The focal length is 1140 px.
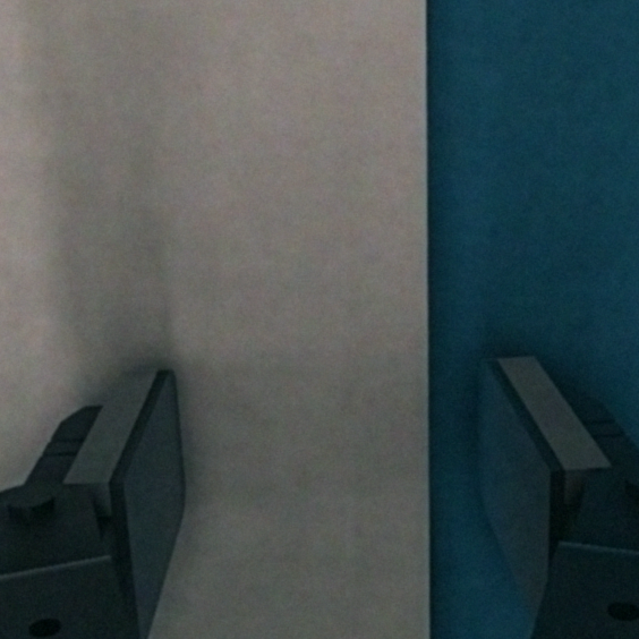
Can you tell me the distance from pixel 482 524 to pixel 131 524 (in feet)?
0.197

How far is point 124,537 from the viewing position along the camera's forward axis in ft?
0.405

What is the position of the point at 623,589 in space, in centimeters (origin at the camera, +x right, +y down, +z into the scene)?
(2.3, 2.1, 8.7)

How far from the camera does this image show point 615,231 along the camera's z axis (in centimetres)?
15.0

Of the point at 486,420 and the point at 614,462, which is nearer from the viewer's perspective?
the point at 614,462

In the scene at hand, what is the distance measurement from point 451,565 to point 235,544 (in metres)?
0.032

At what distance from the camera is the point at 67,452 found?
139 mm

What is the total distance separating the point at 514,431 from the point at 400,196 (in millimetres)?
34

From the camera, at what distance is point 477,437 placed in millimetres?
161

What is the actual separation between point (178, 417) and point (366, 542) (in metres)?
0.033

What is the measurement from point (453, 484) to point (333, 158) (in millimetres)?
50

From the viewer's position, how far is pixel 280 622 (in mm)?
169

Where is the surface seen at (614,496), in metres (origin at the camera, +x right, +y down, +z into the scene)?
(0.029, 0.017, 0.111)

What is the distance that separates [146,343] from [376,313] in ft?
0.104

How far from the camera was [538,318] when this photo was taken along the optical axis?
15.5 centimetres

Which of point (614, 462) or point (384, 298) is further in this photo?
point (384, 298)

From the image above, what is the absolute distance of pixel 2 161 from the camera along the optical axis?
0.149 meters

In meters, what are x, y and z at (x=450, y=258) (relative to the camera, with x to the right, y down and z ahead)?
(0.017, -0.008, 0.152)

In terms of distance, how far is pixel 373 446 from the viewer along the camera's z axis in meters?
0.159

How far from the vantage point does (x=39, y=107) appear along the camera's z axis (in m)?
0.146
